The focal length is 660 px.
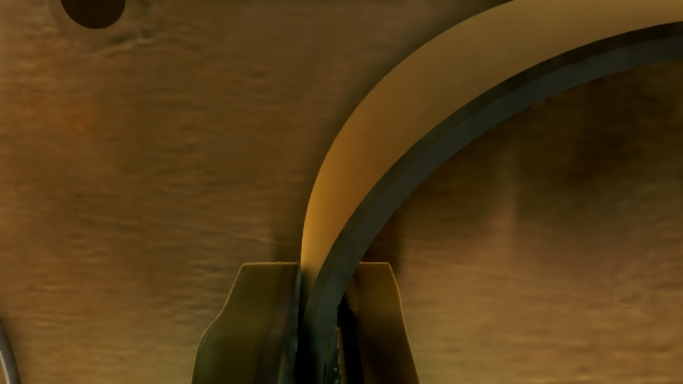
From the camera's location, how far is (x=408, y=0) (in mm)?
90

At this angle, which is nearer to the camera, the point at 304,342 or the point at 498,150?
the point at 304,342

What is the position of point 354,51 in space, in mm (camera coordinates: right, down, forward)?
(2, -20, 93)

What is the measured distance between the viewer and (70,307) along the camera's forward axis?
106mm

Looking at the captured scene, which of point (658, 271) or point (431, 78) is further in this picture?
point (658, 271)

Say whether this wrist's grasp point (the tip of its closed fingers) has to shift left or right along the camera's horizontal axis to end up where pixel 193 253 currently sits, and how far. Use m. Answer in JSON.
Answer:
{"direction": "left", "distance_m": 0.020}

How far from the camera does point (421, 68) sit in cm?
7.8

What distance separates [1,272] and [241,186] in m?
0.043

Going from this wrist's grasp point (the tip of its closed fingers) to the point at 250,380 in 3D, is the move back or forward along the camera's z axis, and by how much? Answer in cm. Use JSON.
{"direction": "back", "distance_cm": 2.9}

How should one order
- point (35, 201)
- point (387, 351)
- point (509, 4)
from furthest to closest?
point (35, 201) → point (509, 4) → point (387, 351)

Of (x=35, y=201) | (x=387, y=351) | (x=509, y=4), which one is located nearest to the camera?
(x=387, y=351)

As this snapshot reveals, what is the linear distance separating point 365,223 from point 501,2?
0.137 feet

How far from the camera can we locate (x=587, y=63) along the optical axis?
60mm

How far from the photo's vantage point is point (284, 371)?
6.1 cm

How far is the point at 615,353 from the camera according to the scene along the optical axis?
10.1cm

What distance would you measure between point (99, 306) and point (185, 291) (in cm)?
1.5

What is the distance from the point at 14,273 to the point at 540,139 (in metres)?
0.084

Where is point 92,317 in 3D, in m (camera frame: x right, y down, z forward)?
(-0.040, 0.020, 0.107)

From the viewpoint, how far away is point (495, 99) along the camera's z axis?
6.2cm

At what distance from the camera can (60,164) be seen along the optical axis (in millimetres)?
100

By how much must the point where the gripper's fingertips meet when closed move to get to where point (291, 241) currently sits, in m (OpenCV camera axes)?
(-0.004, -0.011, 0.016)

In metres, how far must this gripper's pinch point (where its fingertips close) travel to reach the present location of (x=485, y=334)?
0.031

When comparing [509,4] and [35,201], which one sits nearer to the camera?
[509,4]

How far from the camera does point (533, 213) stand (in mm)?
96

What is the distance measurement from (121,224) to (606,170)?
7.3 cm

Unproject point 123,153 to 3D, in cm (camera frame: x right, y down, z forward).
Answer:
(-3.3, -0.6, 9.9)
